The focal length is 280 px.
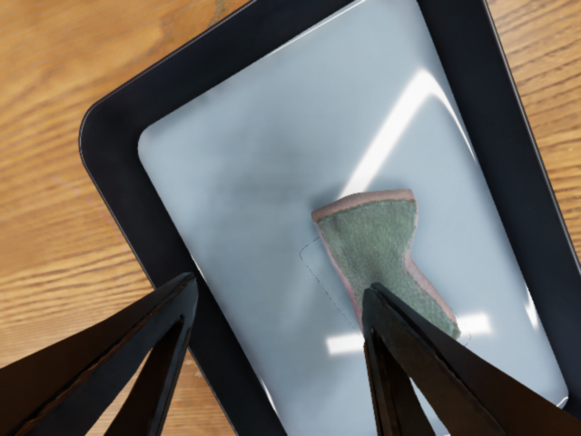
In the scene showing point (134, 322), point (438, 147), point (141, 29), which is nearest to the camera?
point (134, 322)

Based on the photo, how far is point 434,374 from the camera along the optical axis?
0.174ft

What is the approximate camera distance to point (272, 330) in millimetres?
179

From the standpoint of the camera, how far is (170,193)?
171mm

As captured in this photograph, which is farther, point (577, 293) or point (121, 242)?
point (121, 242)

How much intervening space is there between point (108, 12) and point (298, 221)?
6.57 inches

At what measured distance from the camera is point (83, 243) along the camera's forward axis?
200 millimetres

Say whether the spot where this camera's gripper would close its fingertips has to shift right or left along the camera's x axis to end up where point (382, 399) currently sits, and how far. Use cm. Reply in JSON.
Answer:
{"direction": "right", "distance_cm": 2.9}

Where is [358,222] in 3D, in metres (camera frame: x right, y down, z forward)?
(0.033, 0.002, 0.137)

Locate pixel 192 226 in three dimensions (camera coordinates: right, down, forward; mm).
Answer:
(-61, 5, 173)

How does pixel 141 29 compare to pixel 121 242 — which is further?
pixel 121 242

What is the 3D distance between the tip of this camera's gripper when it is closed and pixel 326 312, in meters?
0.087

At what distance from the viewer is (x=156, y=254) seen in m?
0.154

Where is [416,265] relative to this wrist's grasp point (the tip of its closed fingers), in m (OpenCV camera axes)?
(0.073, 0.001, 0.060)

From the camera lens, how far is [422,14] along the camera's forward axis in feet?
0.435

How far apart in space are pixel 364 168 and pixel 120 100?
0.414 ft

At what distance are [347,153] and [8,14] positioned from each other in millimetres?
228

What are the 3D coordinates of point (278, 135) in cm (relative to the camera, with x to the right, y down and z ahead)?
(-0.7, -4.5, 15.5)

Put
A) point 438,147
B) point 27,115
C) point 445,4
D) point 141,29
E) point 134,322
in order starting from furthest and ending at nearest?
point 27,115 > point 141,29 > point 438,147 > point 445,4 > point 134,322

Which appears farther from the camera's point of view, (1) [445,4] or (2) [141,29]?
(2) [141,29]

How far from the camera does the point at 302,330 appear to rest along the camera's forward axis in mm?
176

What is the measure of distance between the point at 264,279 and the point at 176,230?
6.2 cm

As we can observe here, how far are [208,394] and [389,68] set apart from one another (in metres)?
0.245

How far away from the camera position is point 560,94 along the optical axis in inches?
5.51

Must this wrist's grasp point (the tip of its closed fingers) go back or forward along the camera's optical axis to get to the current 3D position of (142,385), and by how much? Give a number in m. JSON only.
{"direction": "back", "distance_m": 0.021}

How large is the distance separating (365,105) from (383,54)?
2.5cm

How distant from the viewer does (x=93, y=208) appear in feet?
0.632
